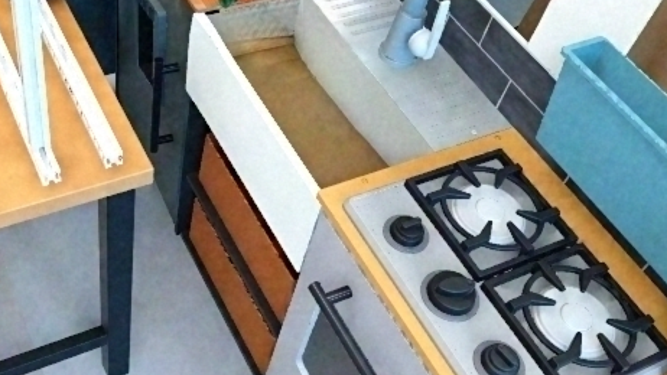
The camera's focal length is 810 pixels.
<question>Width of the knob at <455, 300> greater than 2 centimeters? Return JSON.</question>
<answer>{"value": true}</answer>
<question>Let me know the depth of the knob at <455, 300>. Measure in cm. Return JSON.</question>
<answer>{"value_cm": 78.2}</answer>
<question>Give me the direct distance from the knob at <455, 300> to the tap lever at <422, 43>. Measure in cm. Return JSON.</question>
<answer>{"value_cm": 33.8}</answer>
